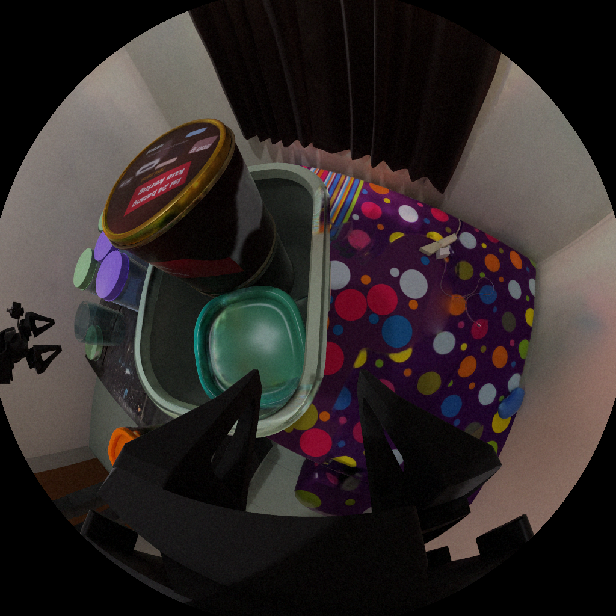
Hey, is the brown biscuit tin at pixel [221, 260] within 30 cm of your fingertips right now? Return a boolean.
true
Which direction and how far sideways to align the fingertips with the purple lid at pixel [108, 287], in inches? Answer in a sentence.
The off-center distance of the purple lid at pixel [108, 287] from the gripper centerline is 14.0 in left.
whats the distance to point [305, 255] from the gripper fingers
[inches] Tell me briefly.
Right now, point [305, 255] is 11.5 in from the gripper tips.
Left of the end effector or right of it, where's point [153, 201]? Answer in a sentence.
To line up with point [153, 201], the gripper must shift left.
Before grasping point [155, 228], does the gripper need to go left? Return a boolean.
true
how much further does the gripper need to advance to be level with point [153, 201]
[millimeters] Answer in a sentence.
Ignoring sideways offset, point [153, 201] is ahead of the fingertips along the gripper's axis by 43 mm.
